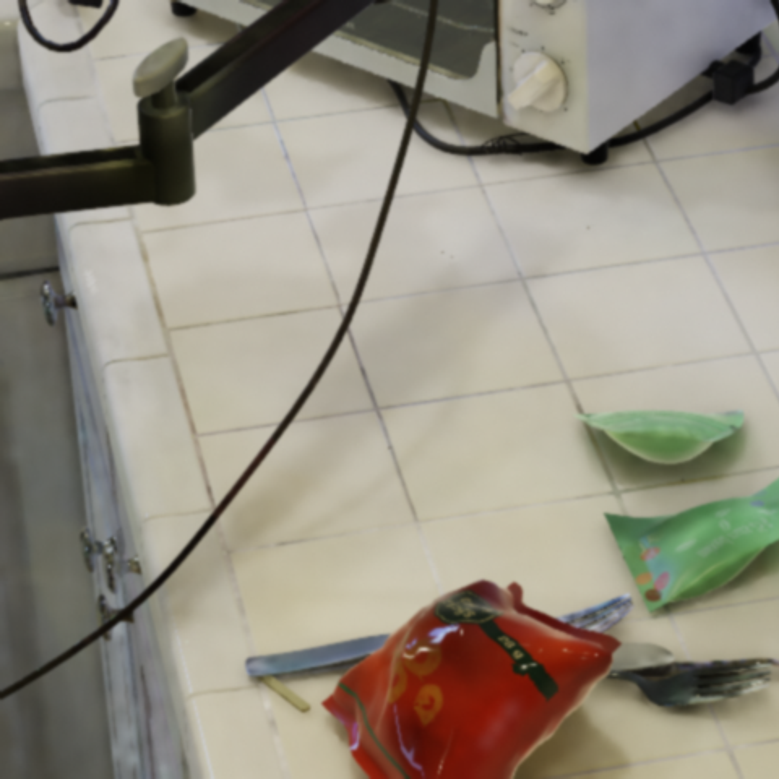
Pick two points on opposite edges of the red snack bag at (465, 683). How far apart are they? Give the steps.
Real span ≈ 9.0 cm
Opposite edges: (404, 625), (535, 748)
Span in pixels = √((535 - 404)² + (748 - 625)²) = 180 px
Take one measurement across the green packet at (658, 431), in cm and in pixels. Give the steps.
Real span ≈ 2.9 cm
Opposite edges: (658, 410), (658, 462)
Span in pixels = 462 - 410 = 52 px
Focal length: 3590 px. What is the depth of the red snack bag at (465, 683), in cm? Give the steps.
Depth = focal length × real span / span in pixels = 3590 × 9.0 / 180 = 179.5 cm
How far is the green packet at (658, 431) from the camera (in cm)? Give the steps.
Depth = focal length × real span / span in pixels = 3590 × 2.9 / 52 = 200.2 cm
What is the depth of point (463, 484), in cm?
197.6
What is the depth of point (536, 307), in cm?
212.2
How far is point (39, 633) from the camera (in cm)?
272.7
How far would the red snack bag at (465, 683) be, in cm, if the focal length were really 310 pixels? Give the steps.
Depth = focal length × real span / span in pixels = 310 × 9.0 / 180 = 15.5 cm
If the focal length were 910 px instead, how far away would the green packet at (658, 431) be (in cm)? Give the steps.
Depth = focal length × real span / span in pixels = 910 × 2.9 / 52 = 50.8 cm
